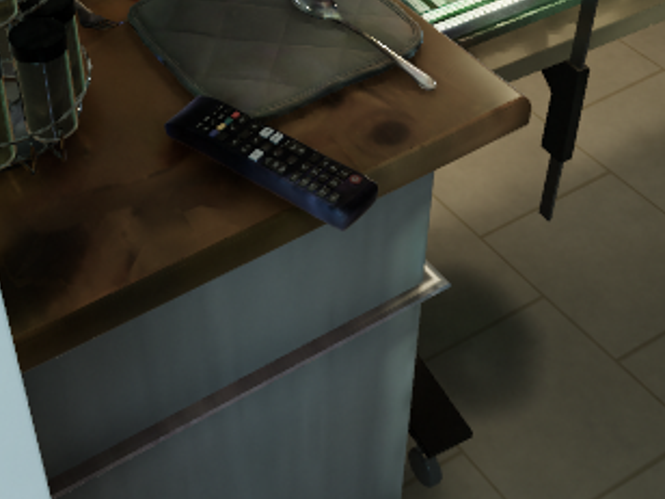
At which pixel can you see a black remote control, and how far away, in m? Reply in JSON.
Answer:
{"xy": [320, 189], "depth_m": 0.861}

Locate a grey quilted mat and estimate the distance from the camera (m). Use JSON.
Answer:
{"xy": [223, 18], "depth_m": 1.028}

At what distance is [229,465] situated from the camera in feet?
3.897

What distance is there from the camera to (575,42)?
1246 mm

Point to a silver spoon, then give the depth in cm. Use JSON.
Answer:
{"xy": [311, 1], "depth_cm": 104.1}

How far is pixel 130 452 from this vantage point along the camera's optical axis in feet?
3.423

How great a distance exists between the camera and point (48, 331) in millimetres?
802

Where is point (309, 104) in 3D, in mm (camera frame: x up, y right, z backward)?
(121, -19, -964)

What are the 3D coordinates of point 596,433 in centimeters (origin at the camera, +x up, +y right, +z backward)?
(-26.8, 38.6, -182.7)

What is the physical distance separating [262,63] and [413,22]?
0.468ft

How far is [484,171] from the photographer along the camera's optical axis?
2.213m

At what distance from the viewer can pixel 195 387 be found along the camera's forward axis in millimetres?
1063

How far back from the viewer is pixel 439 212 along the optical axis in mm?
2135

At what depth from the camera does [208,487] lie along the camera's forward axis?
1.190m
